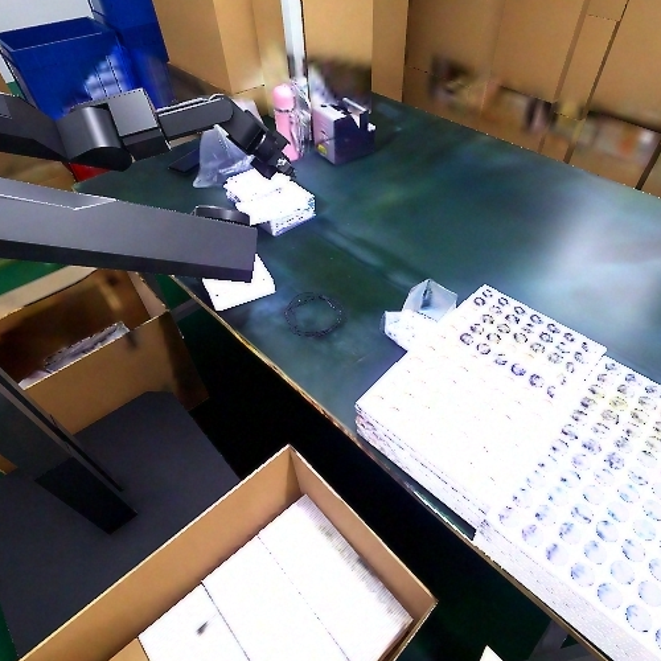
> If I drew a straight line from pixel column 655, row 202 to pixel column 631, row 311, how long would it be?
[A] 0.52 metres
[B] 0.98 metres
A
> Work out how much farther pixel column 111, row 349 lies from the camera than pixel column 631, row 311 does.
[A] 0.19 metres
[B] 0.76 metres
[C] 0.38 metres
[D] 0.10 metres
C
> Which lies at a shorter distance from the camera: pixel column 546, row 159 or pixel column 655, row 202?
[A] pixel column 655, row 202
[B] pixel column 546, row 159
A
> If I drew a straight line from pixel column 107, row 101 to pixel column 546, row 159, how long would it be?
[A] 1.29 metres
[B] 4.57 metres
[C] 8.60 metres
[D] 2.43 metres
A
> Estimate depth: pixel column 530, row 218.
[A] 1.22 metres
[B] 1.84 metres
A
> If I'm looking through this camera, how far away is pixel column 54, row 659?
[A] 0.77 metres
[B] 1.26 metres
A
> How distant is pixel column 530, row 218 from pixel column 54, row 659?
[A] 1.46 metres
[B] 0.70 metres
A
